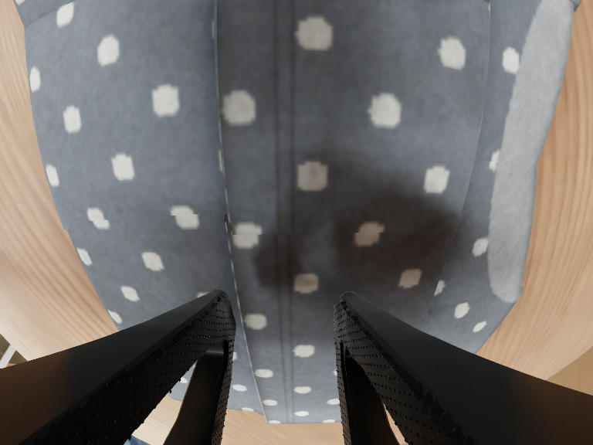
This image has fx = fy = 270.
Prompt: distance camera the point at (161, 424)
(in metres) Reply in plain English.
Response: 0.214 m or so.

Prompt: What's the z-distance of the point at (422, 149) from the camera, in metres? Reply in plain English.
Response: Somewhere near 0.067 m.

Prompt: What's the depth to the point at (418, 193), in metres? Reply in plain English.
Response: Around 0.073 m.

